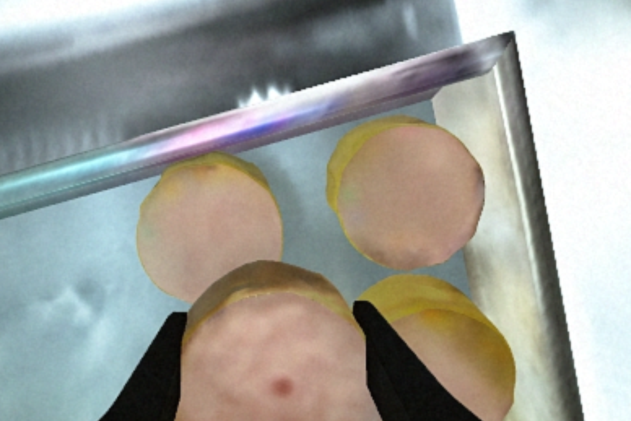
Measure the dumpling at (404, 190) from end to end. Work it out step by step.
True size ≈ 3.9 cm
Edge pixels: (355, 126), (453, 253)
Size in pixels = √((453 - 355)² + (253 - 126)²) = 160 px
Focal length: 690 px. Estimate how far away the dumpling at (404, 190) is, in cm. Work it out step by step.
Depth = focal length × true size / size in pixels = 690 × 3.9 / 160 = 16.8 cm
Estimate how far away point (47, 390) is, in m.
0.205
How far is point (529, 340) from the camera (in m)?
0.178
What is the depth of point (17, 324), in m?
0.203
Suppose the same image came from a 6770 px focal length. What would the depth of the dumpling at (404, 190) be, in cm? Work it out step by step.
Depth = focal length × true size / size in pixels = 6770 × 3.9 / 160 = 165.0 cm
